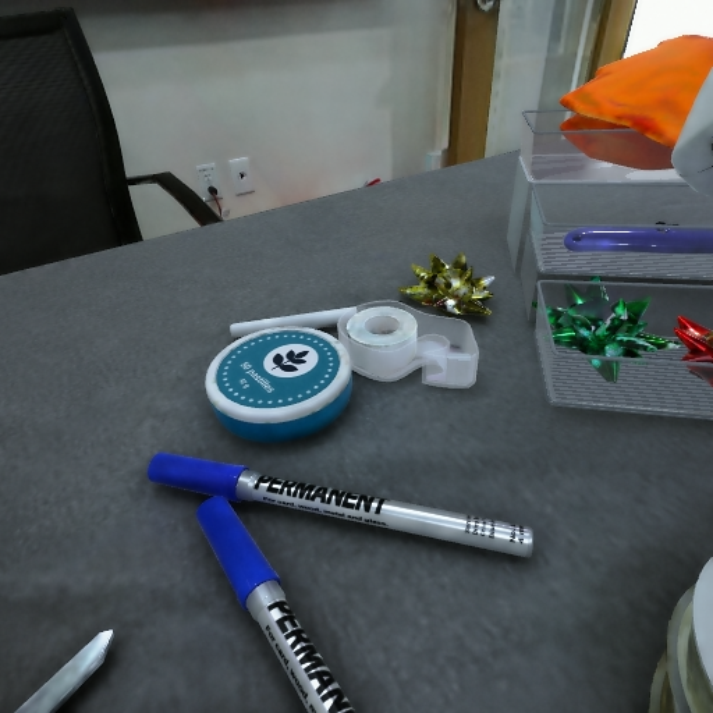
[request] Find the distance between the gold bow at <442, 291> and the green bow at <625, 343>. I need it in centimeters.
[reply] 12.0 cm.
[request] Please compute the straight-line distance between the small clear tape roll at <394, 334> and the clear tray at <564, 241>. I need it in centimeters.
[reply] 11.2 cm.
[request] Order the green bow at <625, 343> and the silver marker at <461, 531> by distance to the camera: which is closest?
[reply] The silver marker.
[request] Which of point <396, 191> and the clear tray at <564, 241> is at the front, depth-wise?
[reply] The clear tray at <564, 241>.
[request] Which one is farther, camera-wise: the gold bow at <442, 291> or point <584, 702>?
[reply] The gold bow at <442, 291>.
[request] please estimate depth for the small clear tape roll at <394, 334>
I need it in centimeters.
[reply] 26.5 cm.
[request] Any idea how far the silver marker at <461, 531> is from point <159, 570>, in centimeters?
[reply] 11.8 cm.
